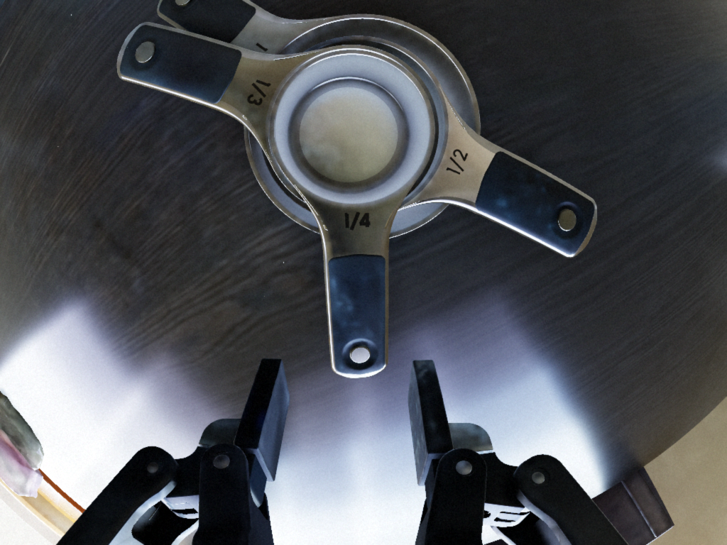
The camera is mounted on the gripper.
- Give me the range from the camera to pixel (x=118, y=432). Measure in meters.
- About 0.248 m.
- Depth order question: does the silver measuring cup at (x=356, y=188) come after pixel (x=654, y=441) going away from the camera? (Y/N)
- N
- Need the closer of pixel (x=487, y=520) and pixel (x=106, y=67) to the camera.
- Should be pixel (x=487, y=520).
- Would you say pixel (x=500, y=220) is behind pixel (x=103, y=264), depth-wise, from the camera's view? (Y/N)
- N
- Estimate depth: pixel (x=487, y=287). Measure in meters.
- Approximately 0.176 m.
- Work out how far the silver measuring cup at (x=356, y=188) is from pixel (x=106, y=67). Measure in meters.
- approx 0.185 m
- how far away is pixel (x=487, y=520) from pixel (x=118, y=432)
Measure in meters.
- My estimate is 0.374 m.
